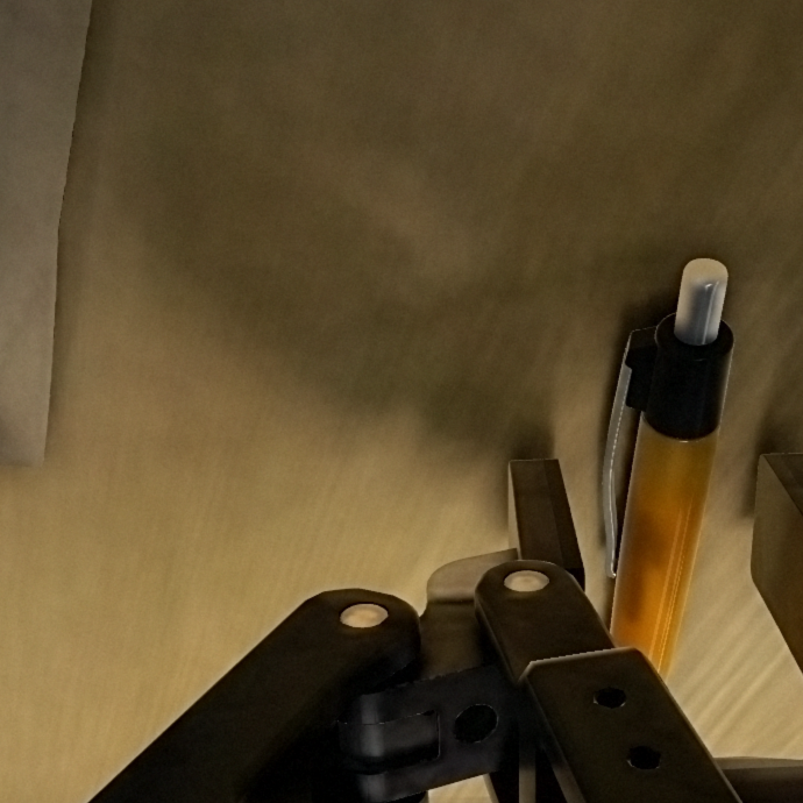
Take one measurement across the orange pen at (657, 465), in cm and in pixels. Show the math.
Physical span ≈ 1.6 cm
Opposite edges: (604, 456), (710, 475)
Span in the image = sqrt((710 - 604)^2 + (475 - 456)^2) = 108 px
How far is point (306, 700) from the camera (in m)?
0.107
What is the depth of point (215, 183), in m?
0.138
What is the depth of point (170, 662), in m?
0.205
